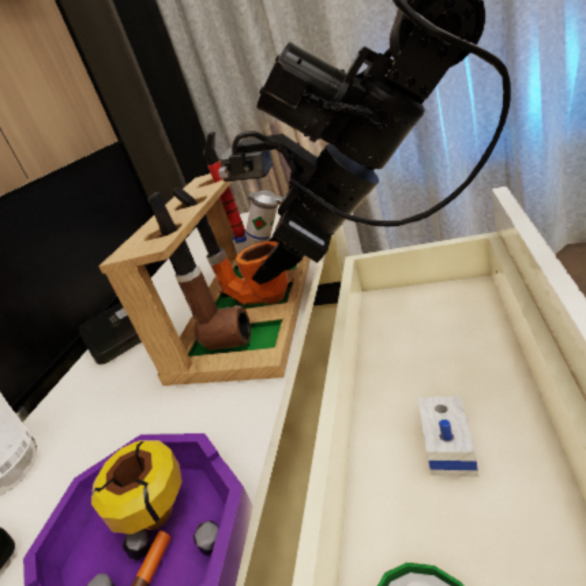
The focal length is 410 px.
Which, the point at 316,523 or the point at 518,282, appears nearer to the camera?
the point at 316,523

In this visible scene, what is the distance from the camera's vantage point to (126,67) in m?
0.772

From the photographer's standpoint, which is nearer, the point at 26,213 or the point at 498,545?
the point at 498,545

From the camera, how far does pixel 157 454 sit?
0.259 m

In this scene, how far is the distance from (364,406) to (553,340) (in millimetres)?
183

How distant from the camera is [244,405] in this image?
35.5 cm

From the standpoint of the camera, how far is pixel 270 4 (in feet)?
2.694

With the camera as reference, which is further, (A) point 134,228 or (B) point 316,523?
(A) point 134,228

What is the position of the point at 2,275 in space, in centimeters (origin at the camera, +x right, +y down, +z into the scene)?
(-35.9, -2.2, 44.0)

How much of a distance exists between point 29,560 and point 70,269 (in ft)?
1.330

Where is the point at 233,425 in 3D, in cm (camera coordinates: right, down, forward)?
(-5.4, 10.7, 33.7)

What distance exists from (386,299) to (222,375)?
1.119 feet

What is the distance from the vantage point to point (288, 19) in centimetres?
88.9

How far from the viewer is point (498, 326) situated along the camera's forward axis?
0.547 meters

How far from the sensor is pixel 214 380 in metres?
0.387

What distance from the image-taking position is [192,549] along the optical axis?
0.249 metres

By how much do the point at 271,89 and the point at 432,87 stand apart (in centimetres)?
11.8
